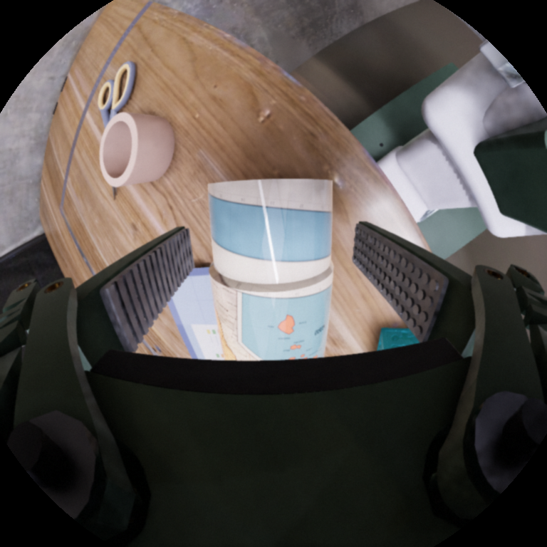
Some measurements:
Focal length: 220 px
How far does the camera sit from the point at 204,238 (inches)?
approx. 8.7 inches
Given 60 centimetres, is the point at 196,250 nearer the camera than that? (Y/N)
Y
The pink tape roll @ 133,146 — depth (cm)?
approx. 14.5 centimetres
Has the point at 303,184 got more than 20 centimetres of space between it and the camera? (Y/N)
N
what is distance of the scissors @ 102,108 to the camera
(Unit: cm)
approx. 17.8 centimetres
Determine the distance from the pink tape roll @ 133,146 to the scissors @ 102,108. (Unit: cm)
approx. 17.3 centimetres
